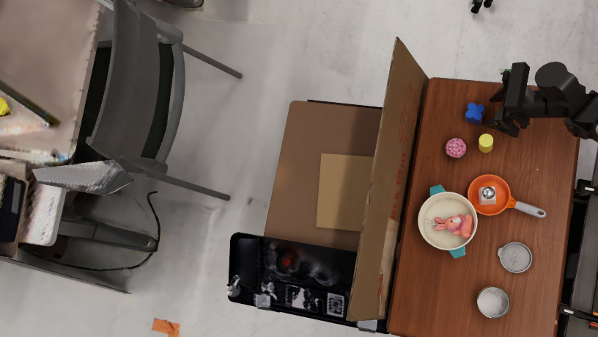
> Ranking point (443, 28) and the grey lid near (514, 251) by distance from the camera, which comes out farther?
point (443, 28)
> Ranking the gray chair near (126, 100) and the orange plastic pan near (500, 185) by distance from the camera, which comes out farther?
the gray chair
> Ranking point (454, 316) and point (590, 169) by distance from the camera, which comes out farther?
point (590, 169)
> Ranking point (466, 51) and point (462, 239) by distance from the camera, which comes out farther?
point (466, 51)
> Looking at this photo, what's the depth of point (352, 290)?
1077 mm
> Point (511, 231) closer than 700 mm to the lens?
no
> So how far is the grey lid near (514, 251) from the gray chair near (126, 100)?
1141 mm
